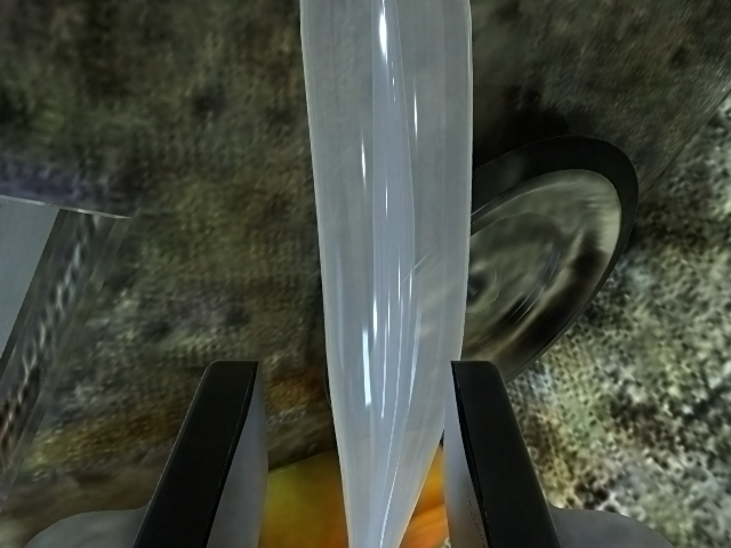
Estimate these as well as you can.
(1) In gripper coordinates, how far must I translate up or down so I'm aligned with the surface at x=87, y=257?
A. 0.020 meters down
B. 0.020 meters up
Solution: B
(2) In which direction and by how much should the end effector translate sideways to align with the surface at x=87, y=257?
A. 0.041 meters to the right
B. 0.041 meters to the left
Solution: B
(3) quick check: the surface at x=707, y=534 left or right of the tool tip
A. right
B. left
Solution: A
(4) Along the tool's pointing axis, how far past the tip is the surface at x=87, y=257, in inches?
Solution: 0.5 inches
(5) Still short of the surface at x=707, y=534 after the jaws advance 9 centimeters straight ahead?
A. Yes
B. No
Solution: B
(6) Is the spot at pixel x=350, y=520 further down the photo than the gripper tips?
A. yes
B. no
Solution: A
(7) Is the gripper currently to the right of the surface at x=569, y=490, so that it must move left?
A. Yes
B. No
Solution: B
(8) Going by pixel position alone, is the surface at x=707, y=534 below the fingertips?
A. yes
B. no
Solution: A
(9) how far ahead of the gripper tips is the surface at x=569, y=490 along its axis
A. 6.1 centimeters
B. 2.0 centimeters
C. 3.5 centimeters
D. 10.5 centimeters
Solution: A
